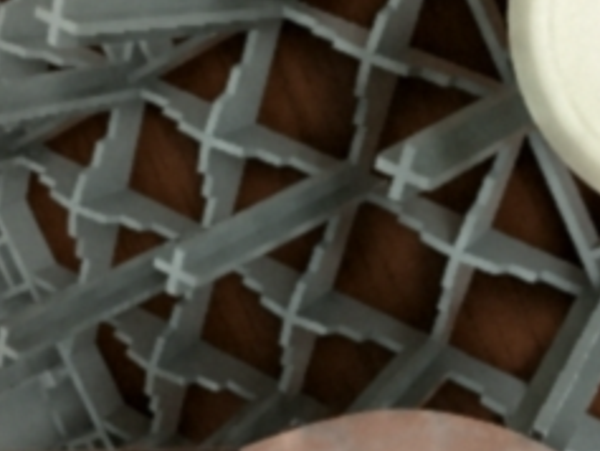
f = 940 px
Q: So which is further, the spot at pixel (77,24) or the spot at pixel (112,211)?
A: The spot at pixel (112,211)
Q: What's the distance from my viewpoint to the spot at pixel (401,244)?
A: Approx. 272mm
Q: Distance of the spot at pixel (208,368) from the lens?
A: Approx. 294mm
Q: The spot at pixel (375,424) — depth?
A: Approx. 144mm
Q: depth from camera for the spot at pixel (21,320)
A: Approx. 218mm
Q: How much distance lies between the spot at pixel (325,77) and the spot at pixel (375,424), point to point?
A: Approx. 145mm
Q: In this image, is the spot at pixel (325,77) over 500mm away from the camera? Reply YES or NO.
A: NO
